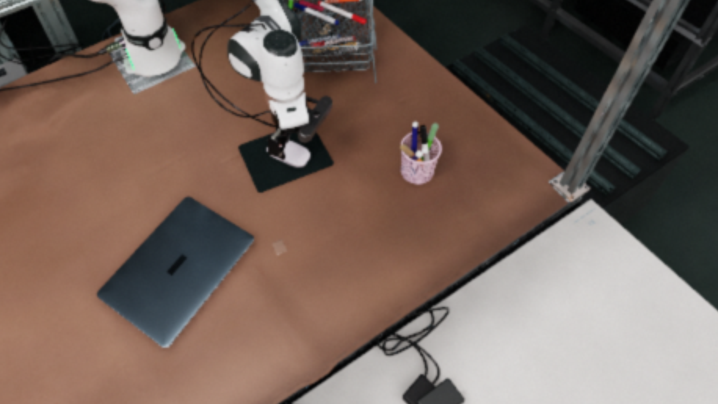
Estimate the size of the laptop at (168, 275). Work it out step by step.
Real size ≈ 30.0 cm
Edge pixels: (131, 322), (218, 214)
Apparent size = √((218 − 131)² + (322 − 214)²) = 139 px
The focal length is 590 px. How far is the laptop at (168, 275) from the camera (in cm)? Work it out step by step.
Depth = focal length × real size ÷ apparent size = 590 × 30.0 ÷ 139 = 127.3 cm
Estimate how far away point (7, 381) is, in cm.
119.5
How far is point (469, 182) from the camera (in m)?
1.440
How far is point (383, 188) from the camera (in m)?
1.441
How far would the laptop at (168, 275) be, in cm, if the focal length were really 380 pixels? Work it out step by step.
Depth = focal length × real size ÷ apparent size = 380 × 30.0 ÷ 139 = 82.0 cm
